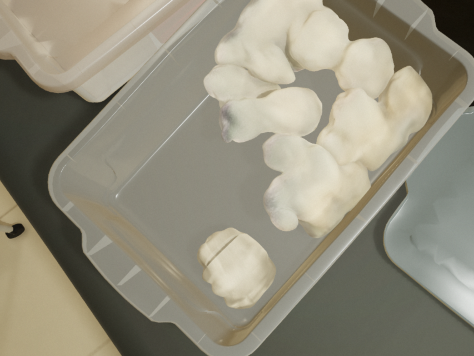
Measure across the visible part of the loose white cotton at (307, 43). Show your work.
True span: about 17.9 cm
Edges: (230, 31), (392, 56)
Apparent span = sqrt((392 - 230)^2 + (56 - 31)^2) = 164 px
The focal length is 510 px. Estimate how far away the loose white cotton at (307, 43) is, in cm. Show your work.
Distance = focal length * true span / apparent span = 510 * 17.9 / 164 = 55.7 cm
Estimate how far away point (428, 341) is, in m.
0.567
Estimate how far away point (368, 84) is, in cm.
55.3
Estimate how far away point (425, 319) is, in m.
0.572
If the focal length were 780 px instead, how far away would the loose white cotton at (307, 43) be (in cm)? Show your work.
Distance = focal length * true span / apparent span = 780 * 17.9 / 164 = 85.1 cm
